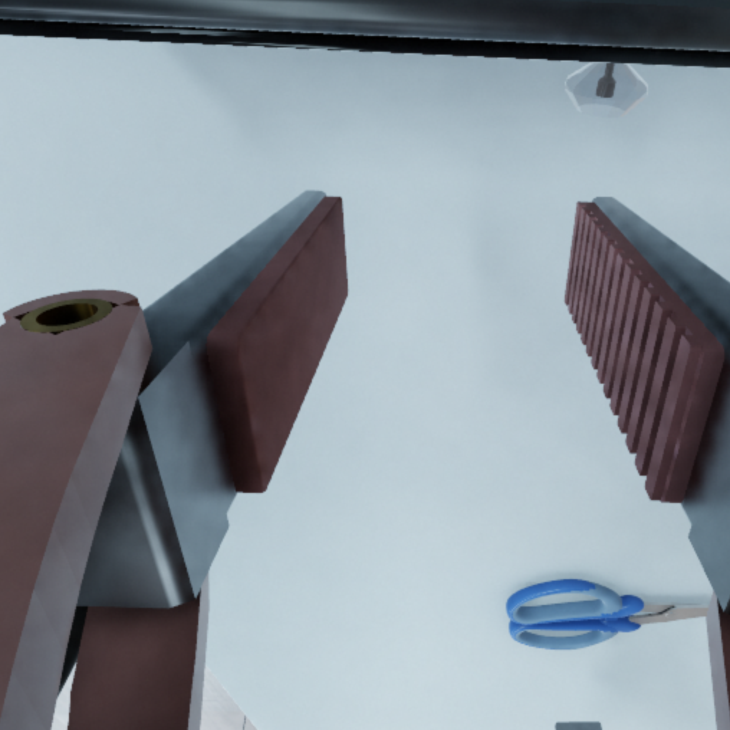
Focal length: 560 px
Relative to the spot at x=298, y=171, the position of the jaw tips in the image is lower.
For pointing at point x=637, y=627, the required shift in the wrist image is down.
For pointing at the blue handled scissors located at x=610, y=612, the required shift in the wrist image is down.
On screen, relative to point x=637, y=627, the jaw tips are higher.
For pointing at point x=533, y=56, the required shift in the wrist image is up.
